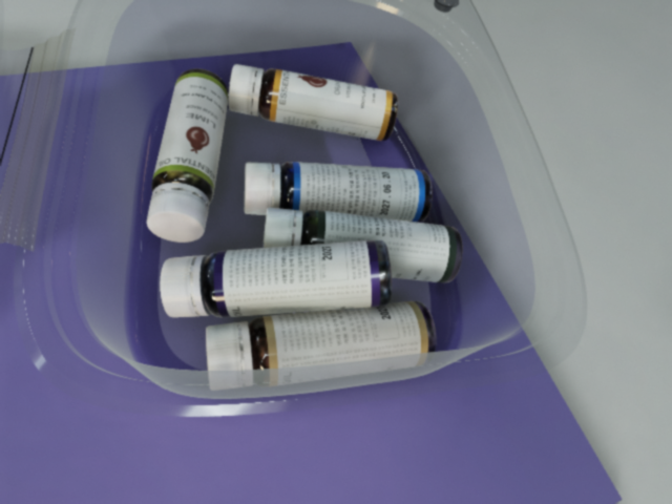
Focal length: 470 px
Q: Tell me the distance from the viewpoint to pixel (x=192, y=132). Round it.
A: Approx. 7 inches.
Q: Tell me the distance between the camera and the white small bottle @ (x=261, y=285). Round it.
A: Approx. 6 inches.
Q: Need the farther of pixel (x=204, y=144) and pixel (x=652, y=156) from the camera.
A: Pixel (x=652, y=156).
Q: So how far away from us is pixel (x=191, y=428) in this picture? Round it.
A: Approx. 6 inches.
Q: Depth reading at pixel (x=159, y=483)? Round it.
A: Approx. 6 inches.
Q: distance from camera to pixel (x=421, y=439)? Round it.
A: Approx. 7 inches.
